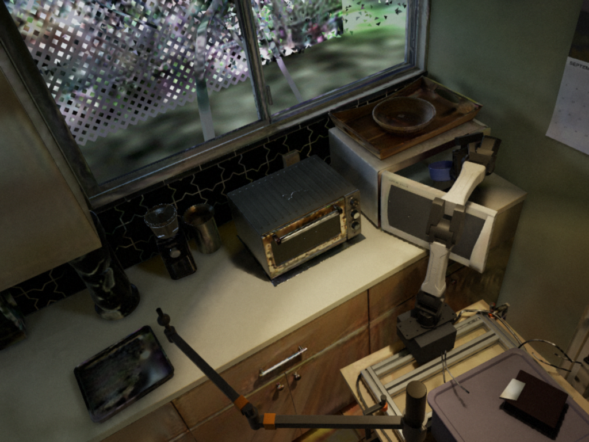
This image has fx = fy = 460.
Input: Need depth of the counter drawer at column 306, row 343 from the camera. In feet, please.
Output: 5.7ft.
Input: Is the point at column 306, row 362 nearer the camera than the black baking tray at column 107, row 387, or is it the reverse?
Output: The black baking tray at column 107, row 387.
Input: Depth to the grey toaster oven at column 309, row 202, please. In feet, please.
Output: 5.6ft.
